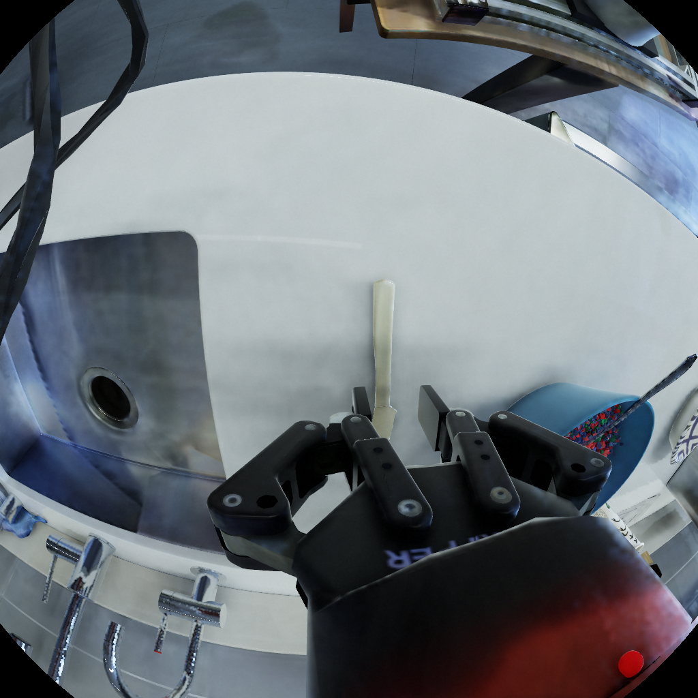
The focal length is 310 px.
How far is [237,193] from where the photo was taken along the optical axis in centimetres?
13.6

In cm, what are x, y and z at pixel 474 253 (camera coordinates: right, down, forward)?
(7.1, -5.4, 15.6)

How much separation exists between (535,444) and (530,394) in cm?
11.7

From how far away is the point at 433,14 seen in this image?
16.5 centimetres

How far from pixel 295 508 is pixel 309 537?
37 millimetres

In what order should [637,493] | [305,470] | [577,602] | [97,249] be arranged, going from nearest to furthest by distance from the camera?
1. [577,602]
2. [305,470]
3. [97,249]
4. [637,493]

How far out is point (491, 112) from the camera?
4.70 inches

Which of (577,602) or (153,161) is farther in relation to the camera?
(153,161)

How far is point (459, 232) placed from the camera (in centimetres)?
15.1

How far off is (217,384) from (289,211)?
11.6 cm

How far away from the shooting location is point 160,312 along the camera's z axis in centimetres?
32.3

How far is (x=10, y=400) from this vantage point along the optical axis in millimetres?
322

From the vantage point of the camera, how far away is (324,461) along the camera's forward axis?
0.114 meters

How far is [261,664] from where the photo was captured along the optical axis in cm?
25.8

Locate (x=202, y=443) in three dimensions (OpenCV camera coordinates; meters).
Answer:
(-0.225, 0.144, 0.416)

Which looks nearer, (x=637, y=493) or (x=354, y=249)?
(x=354, y=249)

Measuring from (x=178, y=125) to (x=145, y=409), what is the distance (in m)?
0.410
